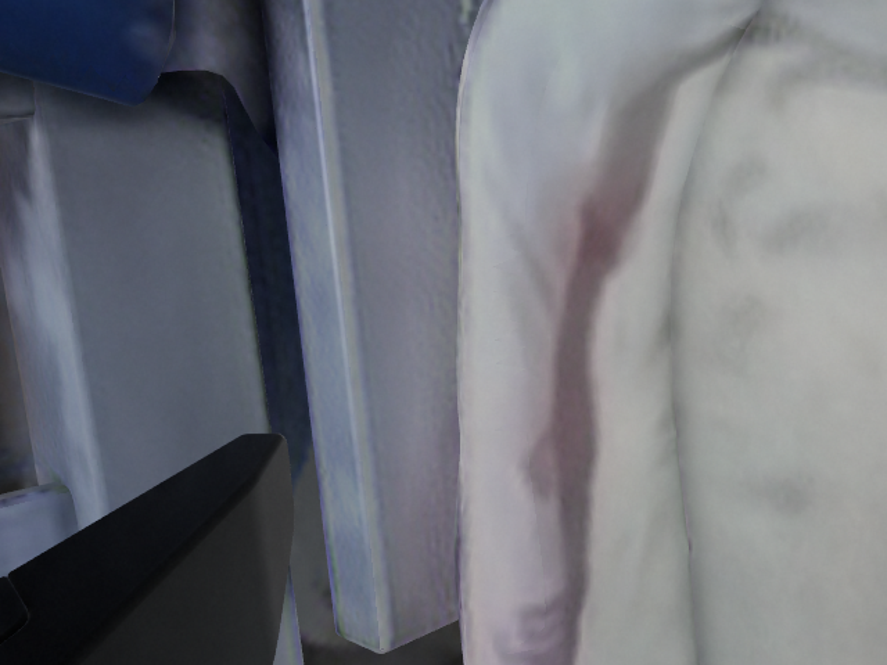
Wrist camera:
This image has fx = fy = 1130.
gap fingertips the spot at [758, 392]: 13.9 cm
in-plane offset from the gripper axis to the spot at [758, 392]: Right: 4.8 cm, then down: 4.9 cm
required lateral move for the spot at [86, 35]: Left
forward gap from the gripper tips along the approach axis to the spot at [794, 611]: 10.5 cm
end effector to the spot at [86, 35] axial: 13.2 cm
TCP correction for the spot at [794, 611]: Right: 5.6 cm, then down: 9.5 cm
